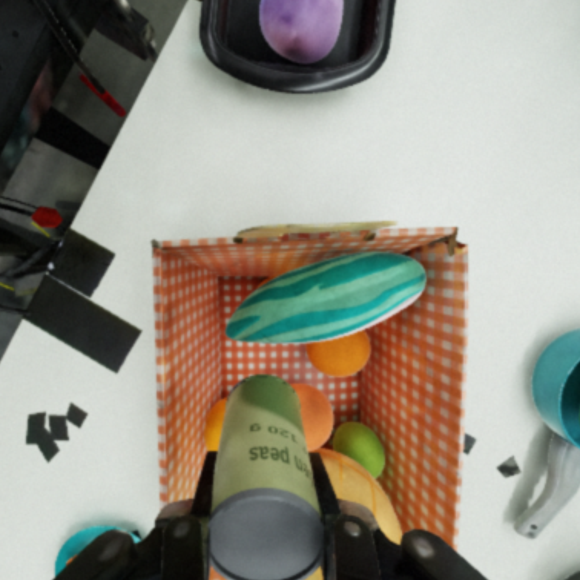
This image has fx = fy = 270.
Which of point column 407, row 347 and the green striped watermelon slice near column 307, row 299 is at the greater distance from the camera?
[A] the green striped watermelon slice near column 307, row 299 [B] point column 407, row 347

B

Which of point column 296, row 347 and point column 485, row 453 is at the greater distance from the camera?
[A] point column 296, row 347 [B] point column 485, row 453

B

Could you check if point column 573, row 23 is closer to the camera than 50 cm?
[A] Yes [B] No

A

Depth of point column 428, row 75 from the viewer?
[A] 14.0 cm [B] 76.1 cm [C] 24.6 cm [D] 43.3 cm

C

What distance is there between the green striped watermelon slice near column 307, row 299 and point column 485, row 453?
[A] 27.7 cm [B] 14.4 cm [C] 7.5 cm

A

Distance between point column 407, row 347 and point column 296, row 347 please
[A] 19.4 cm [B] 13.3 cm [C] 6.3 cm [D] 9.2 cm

D

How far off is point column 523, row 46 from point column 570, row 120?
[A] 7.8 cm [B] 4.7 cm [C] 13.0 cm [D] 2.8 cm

A

